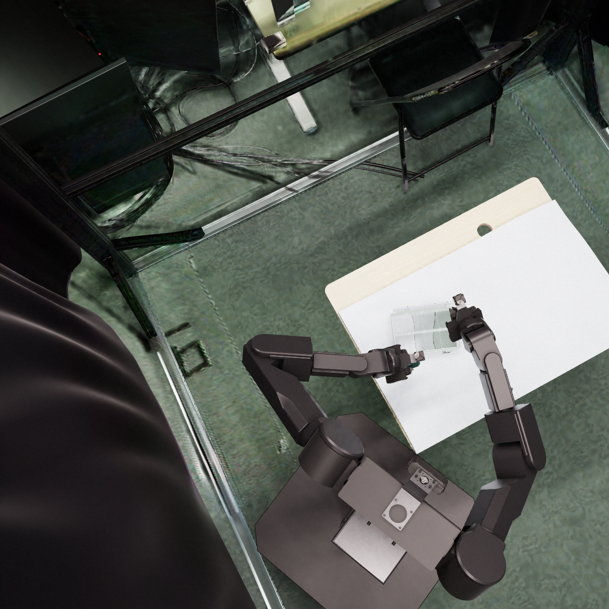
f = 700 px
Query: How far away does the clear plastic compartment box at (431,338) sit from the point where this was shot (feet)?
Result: The camera is 7.1 ft from the clear plastic compartment box at (431,338).
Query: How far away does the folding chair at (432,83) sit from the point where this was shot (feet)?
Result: The camera is 8.6 ft from the folding chair at (432,83).
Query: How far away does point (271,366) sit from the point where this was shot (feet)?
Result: The camera is 6.0 ft from point (271,366).
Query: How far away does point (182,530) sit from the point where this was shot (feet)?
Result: The camera is 7.3 ft from point (182,530).
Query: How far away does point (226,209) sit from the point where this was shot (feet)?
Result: The camera is 9.9 ft from point (226,209).
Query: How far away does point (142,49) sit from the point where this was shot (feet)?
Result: The camera is 9.9 ft from point (142,49).
